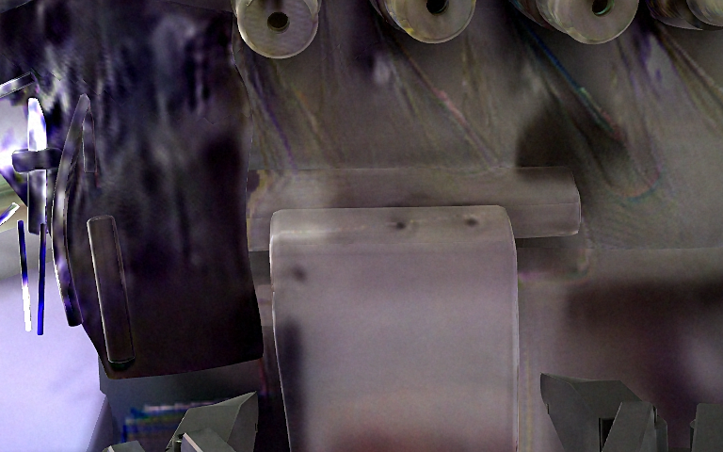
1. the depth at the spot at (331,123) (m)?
Roughly 0.235 m.
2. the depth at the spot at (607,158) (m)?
Roughly 0.239 m.
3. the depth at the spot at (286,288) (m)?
Roughly 0.224 m.
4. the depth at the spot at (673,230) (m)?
Roughly 0.253 m.
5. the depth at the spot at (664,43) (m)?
Roughly 0.225 m.
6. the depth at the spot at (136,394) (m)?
Roughly 0.255 m.
